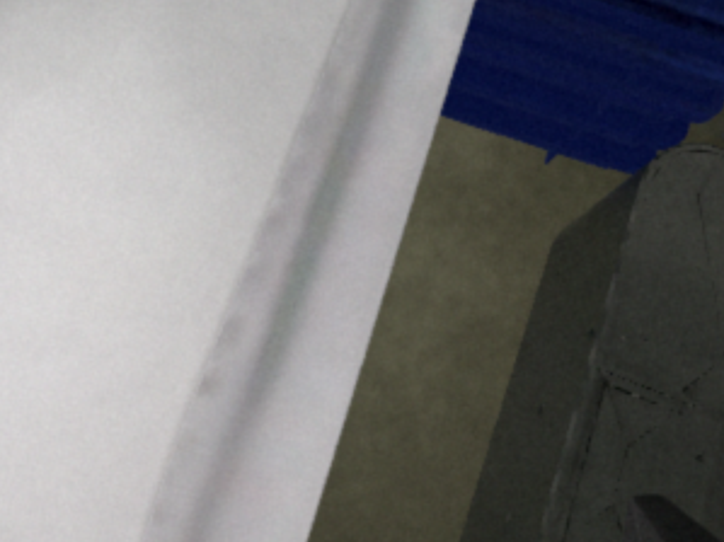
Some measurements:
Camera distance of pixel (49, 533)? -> ~17.4 centimetres
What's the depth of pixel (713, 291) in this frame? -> ~83.1 centimetres
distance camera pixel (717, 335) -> ~82.3 centimetres
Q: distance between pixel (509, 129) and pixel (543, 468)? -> ~33.3 centimetres
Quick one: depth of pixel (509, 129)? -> ~102.5 centimetres
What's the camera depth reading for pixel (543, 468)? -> ~80.8 centimetres
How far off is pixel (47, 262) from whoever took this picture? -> ~18.3 centimetres
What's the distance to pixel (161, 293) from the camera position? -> ~18.5 centimetres
